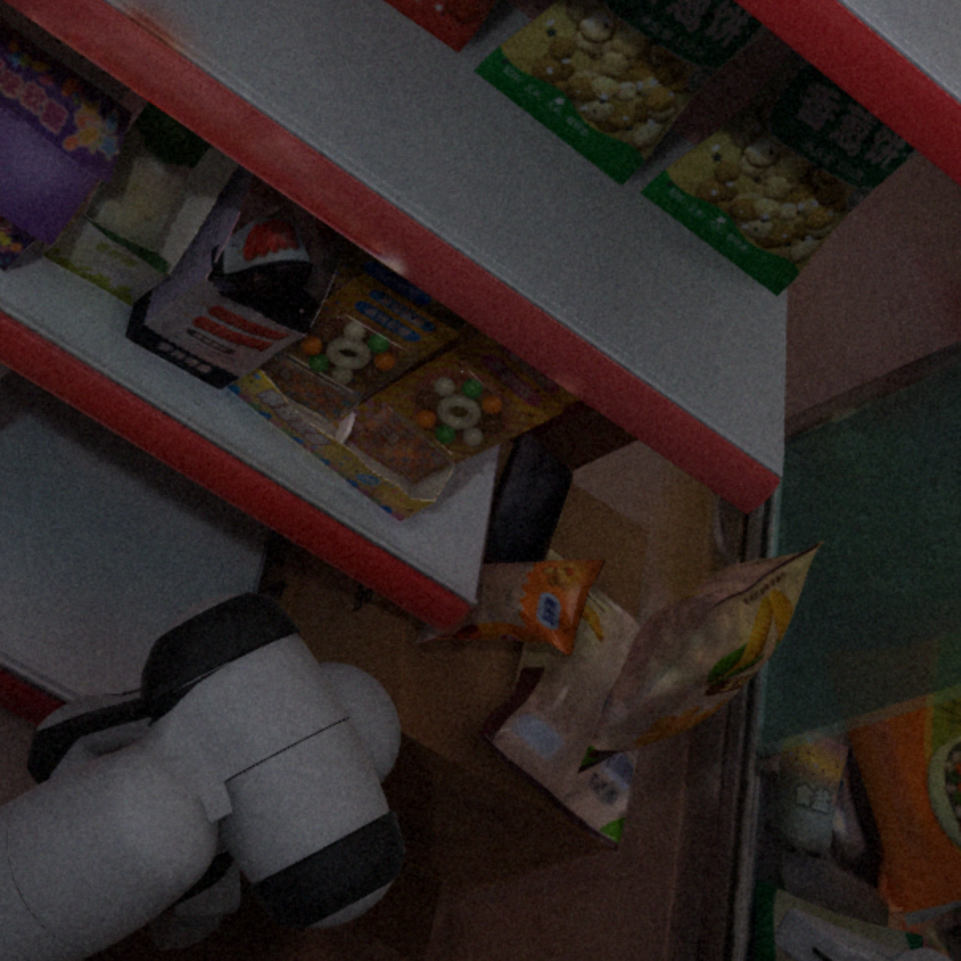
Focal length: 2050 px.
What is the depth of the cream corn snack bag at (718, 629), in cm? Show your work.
Actual size ~ 27.9 cm
Edges: (579, 769), (794, 553)
Size in pixels = sqrt((794 - 579)**2 + (769 - 553)**2) = 305 px
Distance = focal length * actual size / size in pixels = 2050 * 27.9 / 305 = 187.5 cm
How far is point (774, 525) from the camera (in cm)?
287.3
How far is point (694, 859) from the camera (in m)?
2.62
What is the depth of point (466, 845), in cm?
205.7
